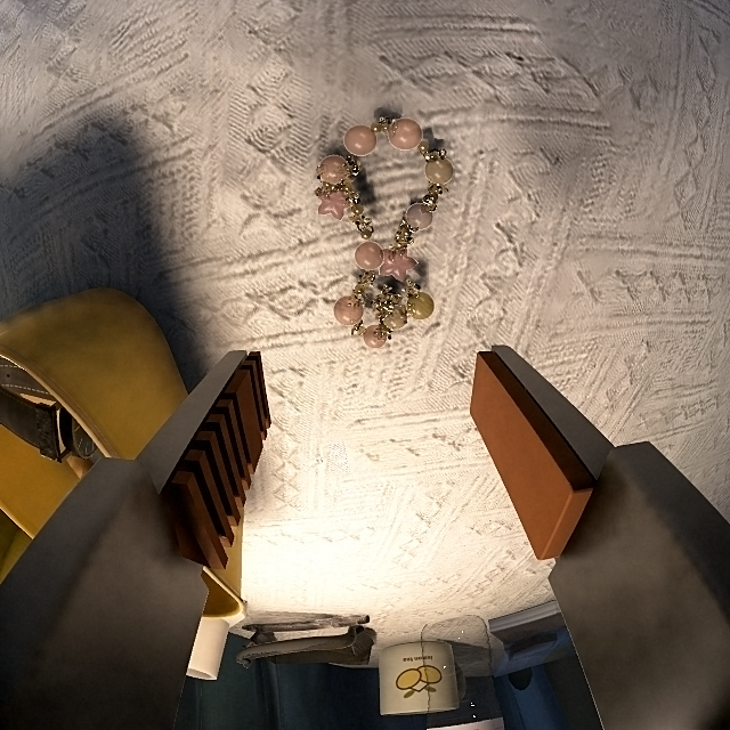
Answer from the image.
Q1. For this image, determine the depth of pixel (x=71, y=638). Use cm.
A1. Pixel (x=71, y=638) sits about 1.5 centimeters away.

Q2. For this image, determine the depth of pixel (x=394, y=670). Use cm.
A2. Pixel (x=394, y=670) sits about 30.0 centimeters away.

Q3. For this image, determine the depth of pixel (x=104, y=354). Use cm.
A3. Pixel (x=104, y=354) sits about 8.3 centimeters away.

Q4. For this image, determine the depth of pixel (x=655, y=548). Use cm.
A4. Pixel (x=655, y=548) sits about 2.2 centimeters away.

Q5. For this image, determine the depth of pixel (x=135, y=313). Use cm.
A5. Pixel (x=135, y=313) sits about 10.4 centimeters away.

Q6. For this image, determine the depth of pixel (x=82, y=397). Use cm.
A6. Pixel (x=82, y=397) sits about 7.0 centimeters away.

